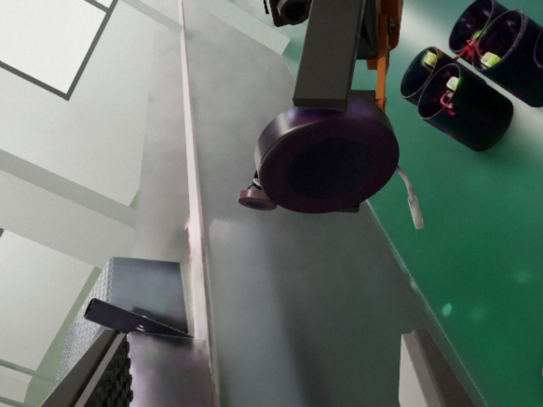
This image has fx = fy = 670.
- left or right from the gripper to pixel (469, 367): right
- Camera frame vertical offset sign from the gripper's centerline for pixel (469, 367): down
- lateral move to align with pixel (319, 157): 1.8 cm to the right
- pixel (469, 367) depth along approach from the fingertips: 32.7 cm
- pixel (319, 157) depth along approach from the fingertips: 10.1 cm
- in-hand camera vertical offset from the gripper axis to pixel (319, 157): 3.7 cm up
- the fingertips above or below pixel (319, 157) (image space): below
